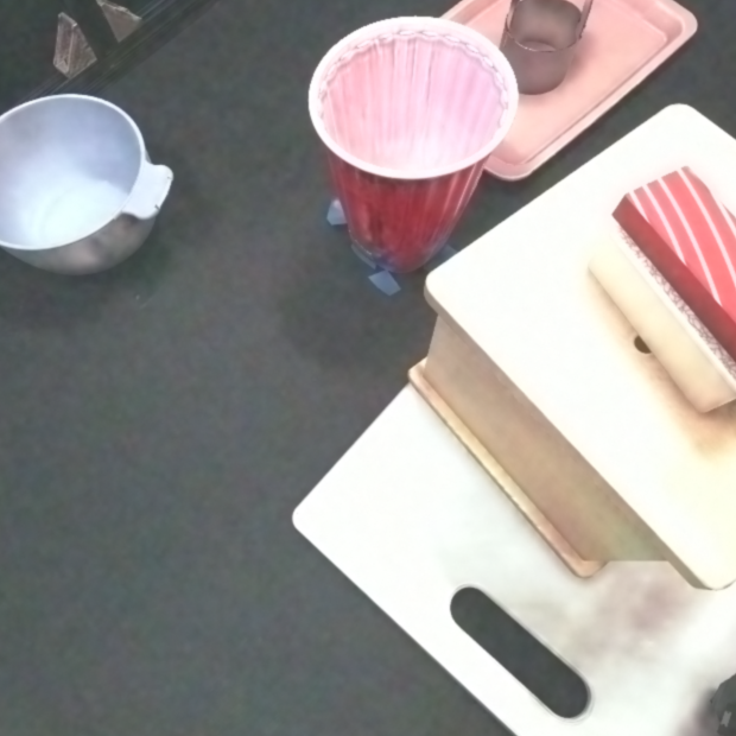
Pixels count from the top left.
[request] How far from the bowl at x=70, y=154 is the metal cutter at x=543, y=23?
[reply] 36.6 centimetres.
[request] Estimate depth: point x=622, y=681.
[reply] 23.7 centimetres.
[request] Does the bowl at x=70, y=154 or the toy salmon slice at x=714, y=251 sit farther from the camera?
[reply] The bowl.
